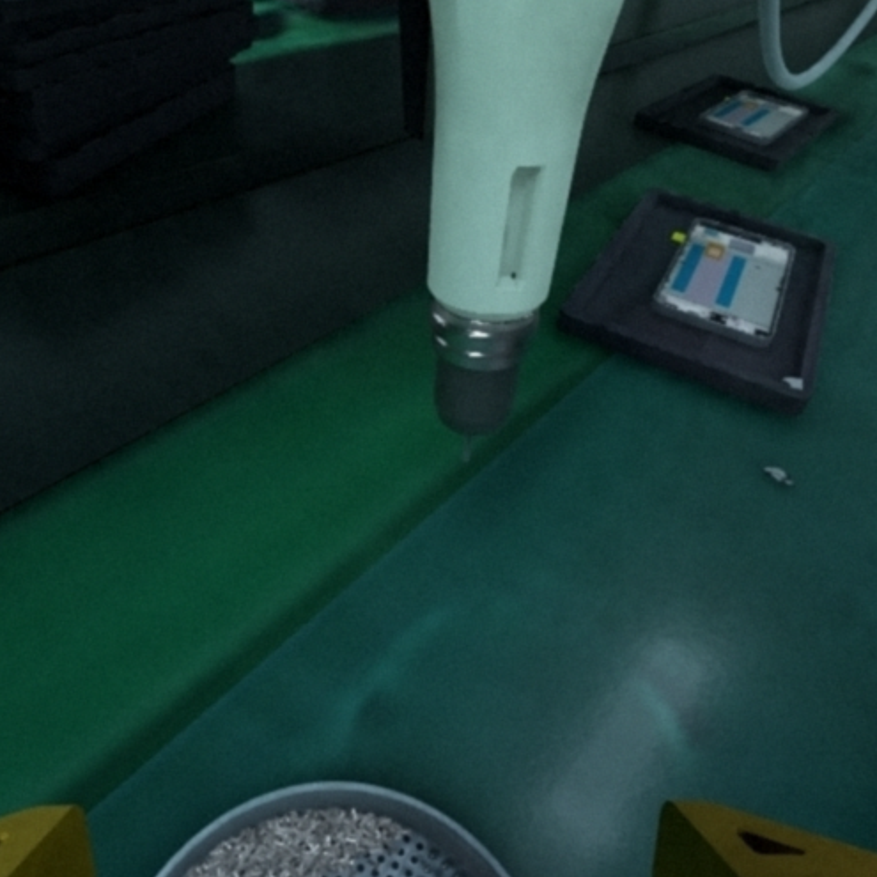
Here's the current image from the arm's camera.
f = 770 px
<question>Estimate depth: point (493, 760).
A: 26.2 centimeters B: 14.5 centimeters C: 8.0 centimeters</question>
<answer>A: 26.2 centimeters</answer>
<question>What is the lateral distance, with direction, from the gripper tips to point (192, 541)?
A: 7.7 centimeters to the left B: 7.7 centimeters to the right</question>
<answer>A: 7.7 centimeters to the left</answer>
<question>Determine whether point (378, 323) is within 65 centimeters of the end-effector fingertips.
A: Yes B: No</question>
<answer>A: Yes</answer>
<question>To get my fingers lined up with point (493, 760), which way and how far do I move sideways?
A: 3.9 centimeters to the right B: 3.9 centimeters to the left</question>
<answer>A: 3.9 centimeters to the right</answer>
<question>In gripper-forward terms, how far away is point (192, 541) from the tips?
A: 21.8 centimeters B: 35.0 centimeters</question>
<answer>A: 21.8 centimeters</answer>
